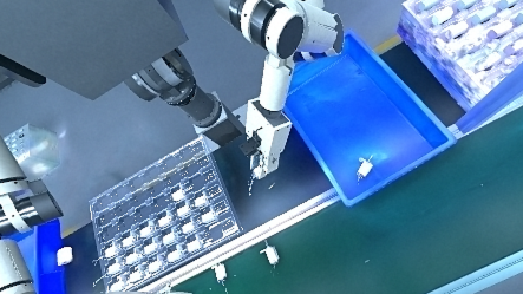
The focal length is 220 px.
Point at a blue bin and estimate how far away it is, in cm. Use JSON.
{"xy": [359, 86], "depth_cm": 67.3}
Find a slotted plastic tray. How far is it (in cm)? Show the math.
Position in the image: (129, 198)
Edges: (96, 250), (224, 182)
Apparent span = sqrt((224 - 96)**2 + (250 - 182)**2) = 145 px
Physical span ~ 49.7 cm
Depth = focal length * physical span / apparent span = 220 * 49.7 / 145 = 75.4 cm
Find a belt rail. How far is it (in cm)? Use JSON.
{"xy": [198, 268], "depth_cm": 65.7}
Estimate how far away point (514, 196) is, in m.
0.529
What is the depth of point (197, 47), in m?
1.895
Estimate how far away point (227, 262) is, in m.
0.650
